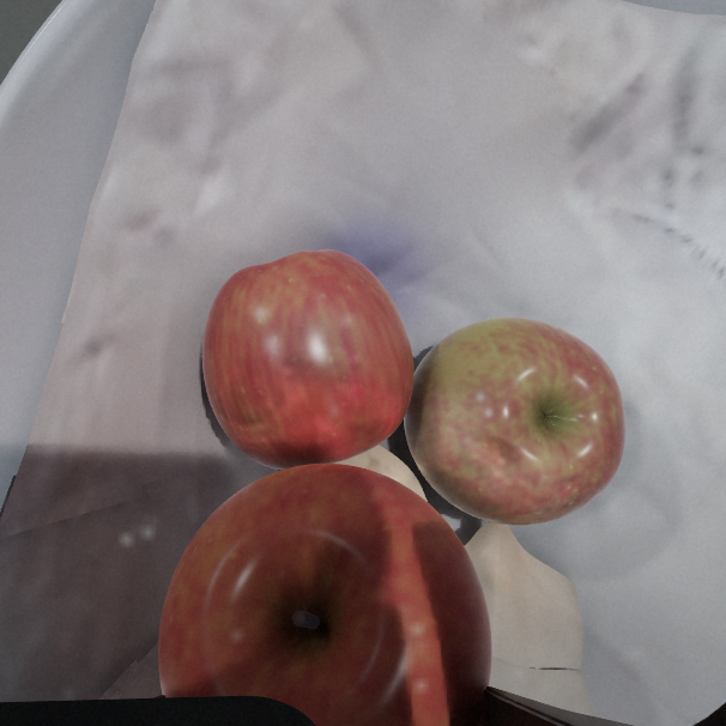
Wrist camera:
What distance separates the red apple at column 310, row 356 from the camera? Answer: 18.4 centimetres.
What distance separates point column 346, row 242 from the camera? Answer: 25.3 centimetres.
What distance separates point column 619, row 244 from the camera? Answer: 24.1 centimetres.
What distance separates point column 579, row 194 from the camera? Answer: 23.7 centimetres.
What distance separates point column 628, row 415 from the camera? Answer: 25.5 centimetres.
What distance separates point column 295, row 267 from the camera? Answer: 19.3 centimetres.
